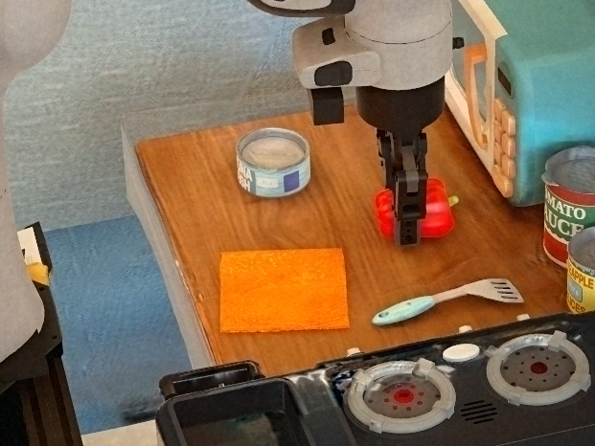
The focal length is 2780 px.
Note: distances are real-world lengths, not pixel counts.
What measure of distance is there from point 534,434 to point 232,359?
0.280m

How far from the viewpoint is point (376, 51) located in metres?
2.243

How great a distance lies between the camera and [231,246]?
2394 mm

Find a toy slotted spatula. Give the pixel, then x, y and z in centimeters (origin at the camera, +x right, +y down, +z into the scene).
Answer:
(419, 307), at (10.1, 7.0, 230.0)

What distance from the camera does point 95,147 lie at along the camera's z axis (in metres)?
2.718

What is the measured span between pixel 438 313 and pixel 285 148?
244 millimetres

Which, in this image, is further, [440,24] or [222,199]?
[222,199]

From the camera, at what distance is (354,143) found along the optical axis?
98.80 inches

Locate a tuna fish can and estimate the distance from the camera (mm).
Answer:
[275,150], 2463 mm

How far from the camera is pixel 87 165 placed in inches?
107.38

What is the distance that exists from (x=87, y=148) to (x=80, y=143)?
0.033ft

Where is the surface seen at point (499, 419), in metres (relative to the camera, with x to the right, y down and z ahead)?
(0.156, 0.152, 2.144)

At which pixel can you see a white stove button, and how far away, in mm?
(463, 352), 2203 mm

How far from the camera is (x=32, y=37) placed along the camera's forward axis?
79.70 inches

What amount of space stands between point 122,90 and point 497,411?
2.247 feet

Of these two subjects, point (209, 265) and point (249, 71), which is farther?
point (249, 71)

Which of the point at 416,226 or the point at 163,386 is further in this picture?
the point at 416,226

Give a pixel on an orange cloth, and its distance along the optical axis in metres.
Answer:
(299,280), 2.349 metres

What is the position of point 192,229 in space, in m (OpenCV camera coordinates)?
(-0.092, 0.005, 2.415)

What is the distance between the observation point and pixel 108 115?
2701 millimetres

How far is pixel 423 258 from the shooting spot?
7.782 ft
